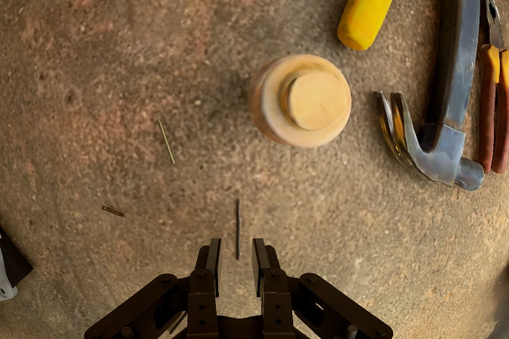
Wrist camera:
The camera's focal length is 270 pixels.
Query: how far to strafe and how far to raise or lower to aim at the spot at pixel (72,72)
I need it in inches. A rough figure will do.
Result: 5 inches to the left, 5 inches up
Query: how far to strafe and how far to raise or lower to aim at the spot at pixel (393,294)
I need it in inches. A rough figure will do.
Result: 6 inches to the right, 3 inches down
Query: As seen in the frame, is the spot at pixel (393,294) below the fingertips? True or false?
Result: True
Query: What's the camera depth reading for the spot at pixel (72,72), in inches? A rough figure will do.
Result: Approx. 7 inches
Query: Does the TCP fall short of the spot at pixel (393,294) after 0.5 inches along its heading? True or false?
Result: True
